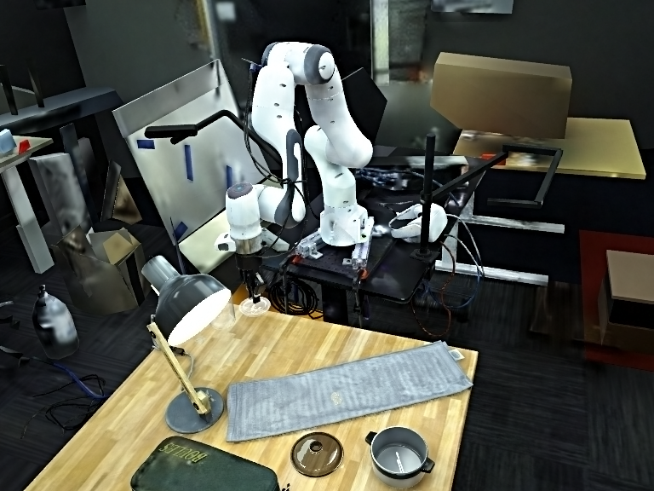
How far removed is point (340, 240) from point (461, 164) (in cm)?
72.2

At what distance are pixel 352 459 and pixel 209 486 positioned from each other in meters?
0.325

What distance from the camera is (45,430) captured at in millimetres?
2339

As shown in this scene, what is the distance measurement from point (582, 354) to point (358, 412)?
160.1 centimetres

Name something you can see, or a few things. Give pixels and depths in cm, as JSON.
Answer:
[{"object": "desk lamp", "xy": [179, 316], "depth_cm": 100.3}, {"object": "grey towel", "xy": [356, 382], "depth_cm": 144.4}, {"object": "clear round lid", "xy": [251, 309], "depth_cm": 158.7}, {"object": "brown pot lid", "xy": [324, 455], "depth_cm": 123.9}, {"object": "grey pot", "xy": [387, 450], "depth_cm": 126.0}]

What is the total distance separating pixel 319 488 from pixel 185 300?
0.528m

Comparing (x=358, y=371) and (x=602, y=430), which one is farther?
(x=602, y=430)

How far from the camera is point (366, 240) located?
1878 millimetres

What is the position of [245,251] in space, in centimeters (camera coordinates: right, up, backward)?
(-22.0, -1.7, -147.3)

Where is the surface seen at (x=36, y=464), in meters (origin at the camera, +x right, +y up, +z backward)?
(-1.171, -0.880, -2.191)

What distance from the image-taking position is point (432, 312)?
2846 mm

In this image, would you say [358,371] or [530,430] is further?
[530,430]

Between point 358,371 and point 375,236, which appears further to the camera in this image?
point 375,236

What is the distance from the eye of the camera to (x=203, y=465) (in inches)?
46.13

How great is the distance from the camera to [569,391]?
2331 millimetres

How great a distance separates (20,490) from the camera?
82.35 inches

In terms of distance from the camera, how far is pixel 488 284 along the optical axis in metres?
3.023

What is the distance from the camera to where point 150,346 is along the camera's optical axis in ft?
9.058
